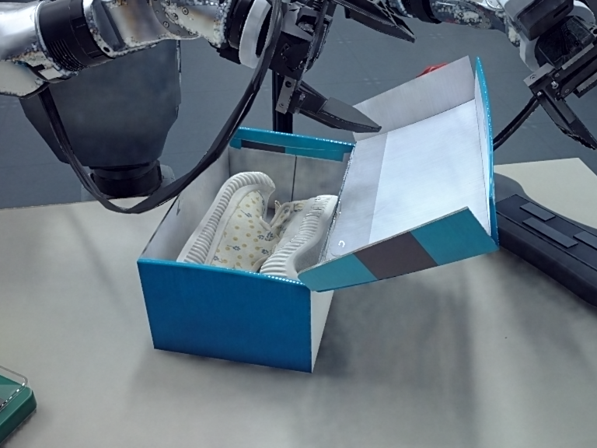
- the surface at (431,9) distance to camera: 67 cm
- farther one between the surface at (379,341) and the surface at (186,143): the surface at (186,143)
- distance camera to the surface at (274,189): 65 cm
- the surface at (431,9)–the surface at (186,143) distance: 184 cm
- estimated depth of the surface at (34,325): 58 cm
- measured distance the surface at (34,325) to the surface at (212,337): 17 cm
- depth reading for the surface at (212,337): 54 cm
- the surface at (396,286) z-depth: 63 cm
